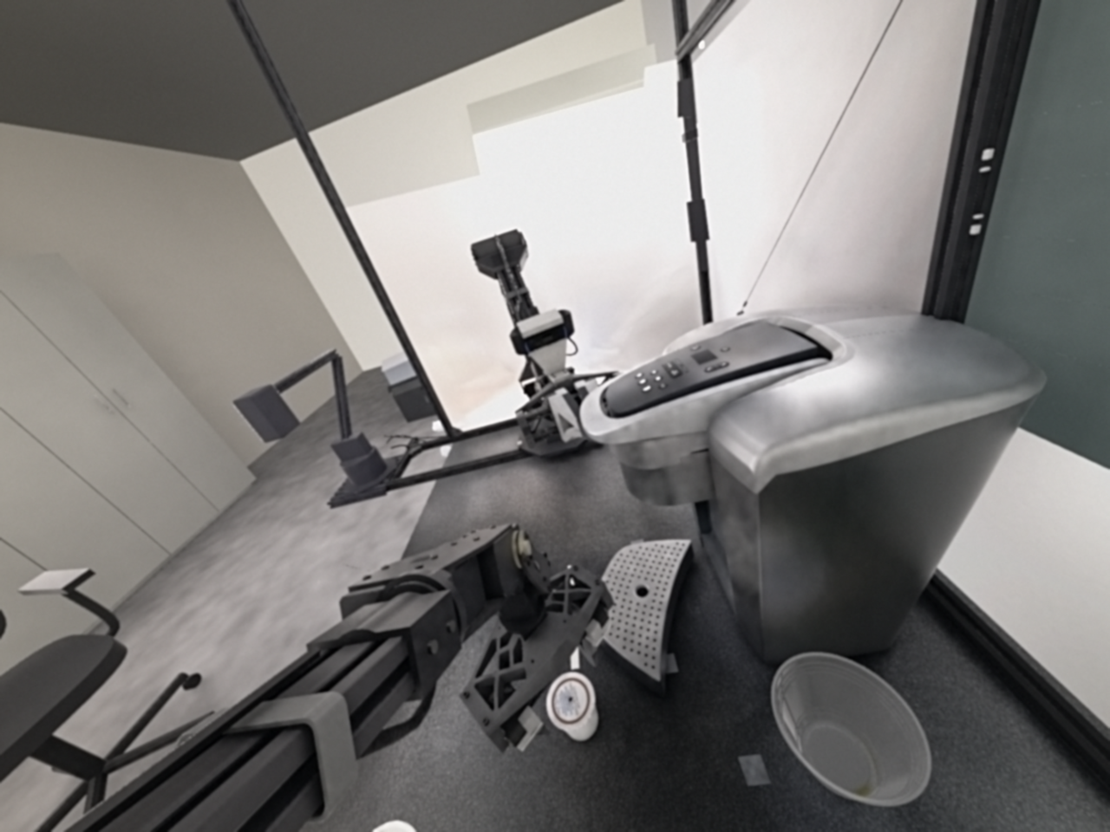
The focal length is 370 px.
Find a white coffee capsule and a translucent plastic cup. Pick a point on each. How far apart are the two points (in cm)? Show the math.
White coffee capsule: pixel (567, 713), depth ~ 37.1 cm
Translucent plastic cup: pixel (823, 718), depth ~ 34.4 cm
Gap in the image plane ~ 23.9 cm
Depth gap = 37.1 - 34.4 = 2.7 cm
Distance = sqrt(gap in the image plane**2 + depth gap**2) = sqrt(23.9**2 + 2.7**2) = 24.1 cm
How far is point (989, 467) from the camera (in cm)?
25.3
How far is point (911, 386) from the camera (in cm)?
23.7
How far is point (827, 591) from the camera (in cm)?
31.8
